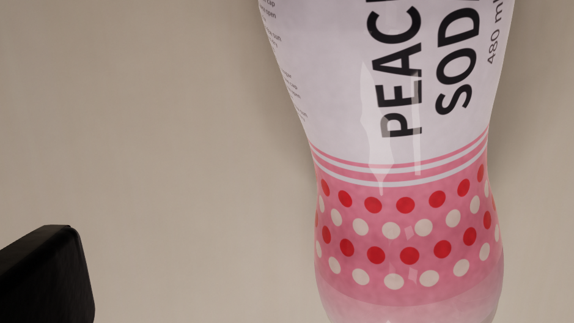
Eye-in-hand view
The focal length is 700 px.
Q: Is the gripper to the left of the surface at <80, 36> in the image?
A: no
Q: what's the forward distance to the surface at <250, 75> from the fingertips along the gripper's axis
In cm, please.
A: 13.9cm
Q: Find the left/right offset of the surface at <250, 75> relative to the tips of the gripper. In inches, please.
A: 1.6in to the left
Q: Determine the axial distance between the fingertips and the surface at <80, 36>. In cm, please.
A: 12.8cm
